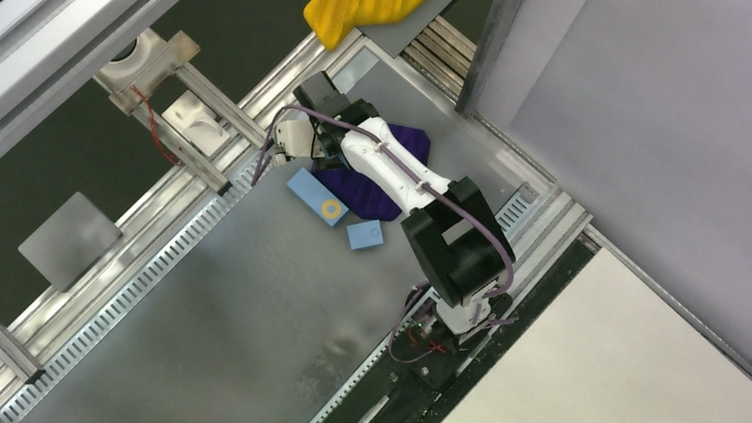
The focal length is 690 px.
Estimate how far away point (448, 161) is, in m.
1.22
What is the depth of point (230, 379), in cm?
113.2
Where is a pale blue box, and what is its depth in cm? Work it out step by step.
Position in the image: (333, 207)
Edge pixels: (294, 175), (341, 219)
Size in pixels = √((341 − 294)² + (219 − 175)²) = 64 px
Actual size ≈ 11.2 cm
Distance from the camera = focal length × actual size ÷ size in pixels = 690 × 11.2 ÷ 64 = 120.7 cm
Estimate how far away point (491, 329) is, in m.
1.16
